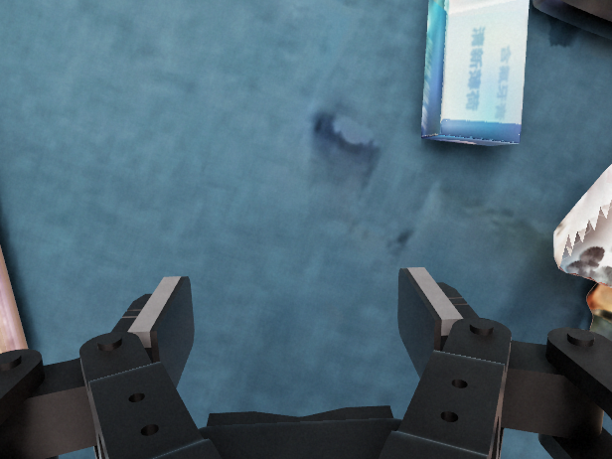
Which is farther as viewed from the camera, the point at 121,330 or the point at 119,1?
the point at 119,1

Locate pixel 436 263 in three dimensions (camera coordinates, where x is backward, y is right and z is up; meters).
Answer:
(-0.276, 0.071, -0.018)

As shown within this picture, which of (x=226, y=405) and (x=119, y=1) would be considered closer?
(x=119, y=1)

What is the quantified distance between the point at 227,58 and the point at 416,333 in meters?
0.19

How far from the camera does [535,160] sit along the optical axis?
0.872ft

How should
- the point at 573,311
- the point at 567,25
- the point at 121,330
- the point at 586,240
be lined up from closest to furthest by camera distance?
1. the point at 121,330
2. the point at 586,240
3. the point at 567,25
4. the point at 573,311

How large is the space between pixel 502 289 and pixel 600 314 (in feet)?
0.17

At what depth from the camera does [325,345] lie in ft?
0.94

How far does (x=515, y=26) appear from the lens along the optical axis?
0.744 feet

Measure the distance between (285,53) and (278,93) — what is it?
0.069 ft

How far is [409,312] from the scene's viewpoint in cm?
14.2

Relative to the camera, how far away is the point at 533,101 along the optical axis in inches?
10.28

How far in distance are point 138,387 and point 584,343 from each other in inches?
3.32

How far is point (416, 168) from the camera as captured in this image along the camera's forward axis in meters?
0.27

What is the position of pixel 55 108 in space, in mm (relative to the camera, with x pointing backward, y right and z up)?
(-268, -134, 65)

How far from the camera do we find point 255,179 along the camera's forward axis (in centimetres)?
27.1

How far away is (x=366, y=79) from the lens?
0.858ft

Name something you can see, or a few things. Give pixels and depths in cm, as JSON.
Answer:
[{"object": "brown wooden rod", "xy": [0, 310], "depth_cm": 26.6}]
